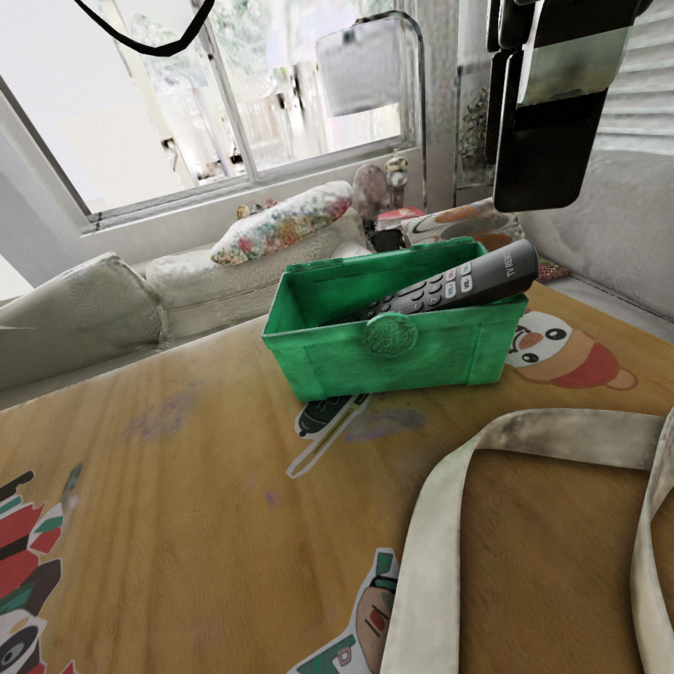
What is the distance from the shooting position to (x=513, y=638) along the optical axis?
109 millimetres

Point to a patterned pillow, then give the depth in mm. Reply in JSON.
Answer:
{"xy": [285, 231], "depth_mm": 1370}

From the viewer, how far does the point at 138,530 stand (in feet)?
0.534

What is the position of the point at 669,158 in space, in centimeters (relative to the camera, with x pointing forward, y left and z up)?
(86.7, -91.9, 49.3)

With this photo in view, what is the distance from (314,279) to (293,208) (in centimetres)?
126.7

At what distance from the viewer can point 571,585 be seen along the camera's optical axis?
0.117m

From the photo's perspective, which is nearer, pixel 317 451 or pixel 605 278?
pixel 317 451

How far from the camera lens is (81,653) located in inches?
5.01

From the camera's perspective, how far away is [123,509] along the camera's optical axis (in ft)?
0.569

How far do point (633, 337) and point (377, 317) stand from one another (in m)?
0.174

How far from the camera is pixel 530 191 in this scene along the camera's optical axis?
0.295ft

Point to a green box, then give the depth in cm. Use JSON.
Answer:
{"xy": [367, 354], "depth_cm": 18.2}

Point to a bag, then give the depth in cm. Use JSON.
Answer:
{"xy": [432, 615], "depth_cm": 10.8}

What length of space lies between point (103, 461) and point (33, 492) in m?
0.040

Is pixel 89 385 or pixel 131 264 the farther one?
pixel 131 264

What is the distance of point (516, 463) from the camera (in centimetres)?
15.4

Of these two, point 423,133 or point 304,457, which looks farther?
point 423,133

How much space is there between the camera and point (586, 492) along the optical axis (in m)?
0.139

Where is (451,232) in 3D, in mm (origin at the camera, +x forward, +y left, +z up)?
(1272, -462, 422)

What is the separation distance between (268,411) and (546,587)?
0.160m
